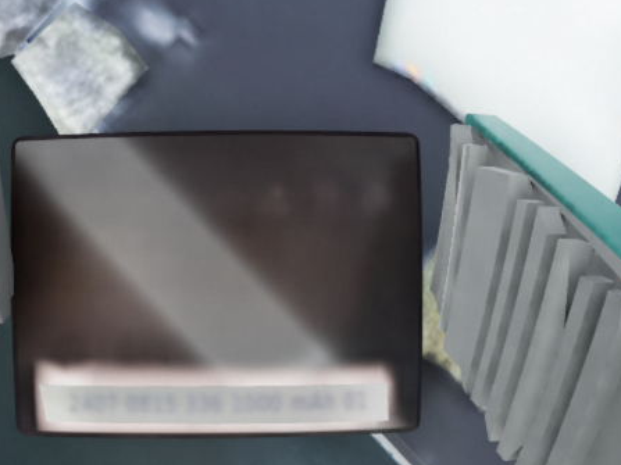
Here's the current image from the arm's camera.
camera to the mottled whitish scrap at column 65, row 67 distance pls
(in m) Answer in a sentence. -> From where the picture was taken, the mottled whitish scrap at column 65, row 67 is about 0.116 meters away.
Range to the brown block at column 111, row 279? (in m) Answer in a sentence. -> The brown block at column 111, row 279 lies at roughly 0.083 meters from the camera.
From the camera, how far is pixel column 403, row 318? (in m) Answer in a sentence. -> From the lens, pixel column 403, row 318 is about 0.088 meters away.
Does pixel column 199, row 61 appear deeper in the image than pixel column 70, row 170? (yes/no) -> yes
Which is closer to where the photo was taken from, pixel column 613, row 193 or pixel column 282, row 276? Answer in a sentence. -> Measured from the camera, the closer of pixel column 613, row 193 and pixel column 282, row 276 is pixel column 282, row 276.
distance camera pixel column 138, row 93
(in m) Answer in a sentence. -> The distance from the camera to pixel column 138, row 93 is 0.121 meters.
